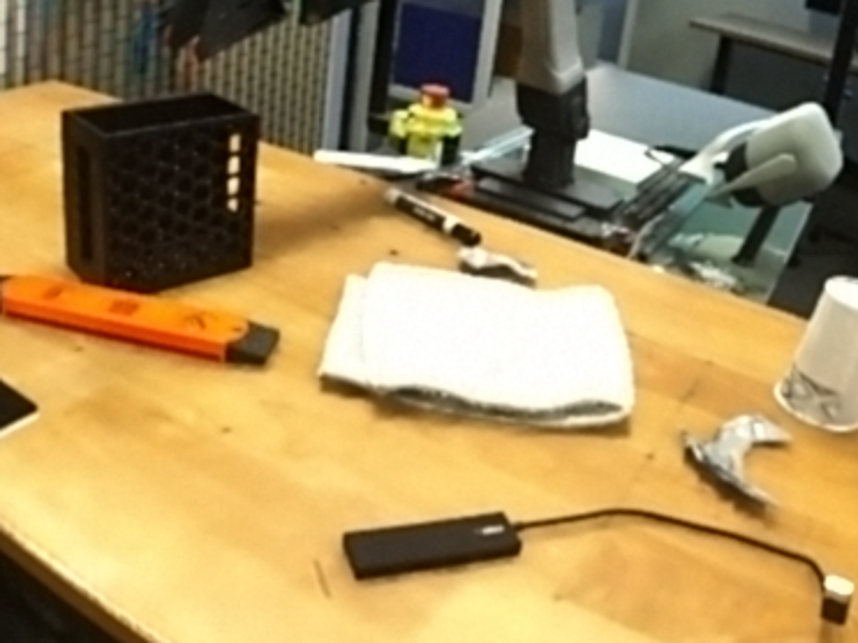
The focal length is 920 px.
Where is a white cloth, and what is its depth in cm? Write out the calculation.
Position in the image: (461, 371)
Edge pixels: (330, 331), (631, 364)
Size in pixels = √((631 − 330)² + (364 − 331)²) = 303 px
Real size ≈ 21.6 cm
Depth = focal length × real size / size in pixels = 920 × 21.6 / 303 = 65.6 cm
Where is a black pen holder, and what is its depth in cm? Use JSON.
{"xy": [139, 158], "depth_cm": 63.8}
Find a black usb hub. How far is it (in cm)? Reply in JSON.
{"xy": [419, 553], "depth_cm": 45.3}
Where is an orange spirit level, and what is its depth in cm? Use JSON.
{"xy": [165, 324], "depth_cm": 61.9}
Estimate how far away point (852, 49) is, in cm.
123.0
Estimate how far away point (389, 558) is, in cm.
44.8
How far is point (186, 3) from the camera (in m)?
0.70
